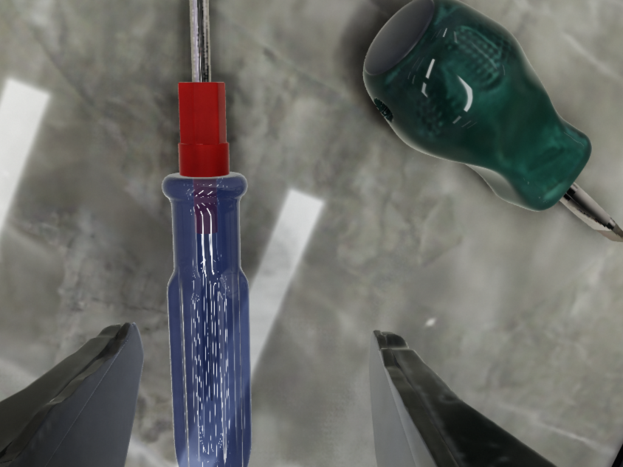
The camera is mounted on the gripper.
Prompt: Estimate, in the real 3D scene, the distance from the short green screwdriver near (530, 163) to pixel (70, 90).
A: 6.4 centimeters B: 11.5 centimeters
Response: B

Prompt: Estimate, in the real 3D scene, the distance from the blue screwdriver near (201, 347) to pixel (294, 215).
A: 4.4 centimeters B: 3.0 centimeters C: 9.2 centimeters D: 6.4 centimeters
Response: A

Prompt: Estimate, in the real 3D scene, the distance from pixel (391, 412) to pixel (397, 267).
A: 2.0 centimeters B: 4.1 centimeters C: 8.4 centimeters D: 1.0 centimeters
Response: C

